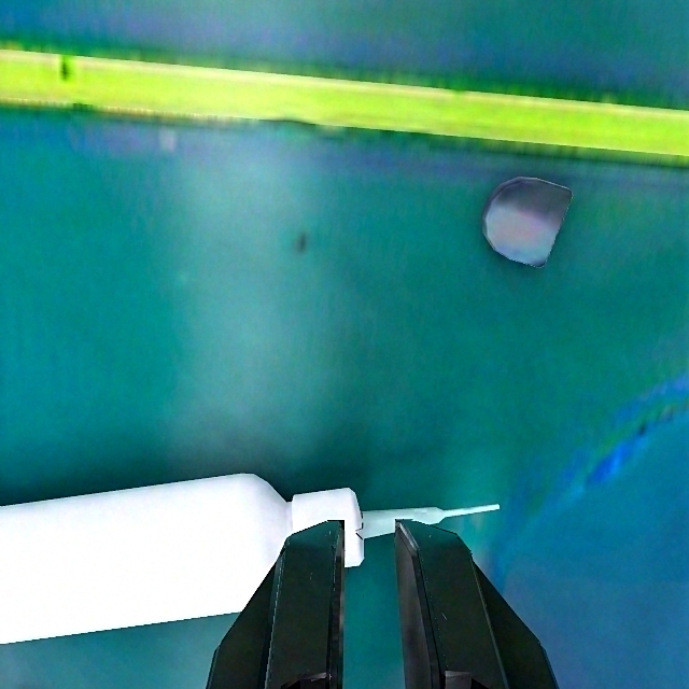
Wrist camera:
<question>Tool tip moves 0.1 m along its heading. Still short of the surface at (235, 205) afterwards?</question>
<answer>no</answer>
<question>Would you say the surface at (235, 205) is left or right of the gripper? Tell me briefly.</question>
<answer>Left, no doubt.</answer>
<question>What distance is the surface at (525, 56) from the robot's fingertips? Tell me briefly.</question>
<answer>About 0.104 m.</answer>
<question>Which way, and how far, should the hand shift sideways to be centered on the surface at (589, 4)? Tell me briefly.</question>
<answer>0.047 m to the right.</answer>
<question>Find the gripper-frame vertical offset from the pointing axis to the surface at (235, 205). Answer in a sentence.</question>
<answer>Move 0.052 m up.</answer>
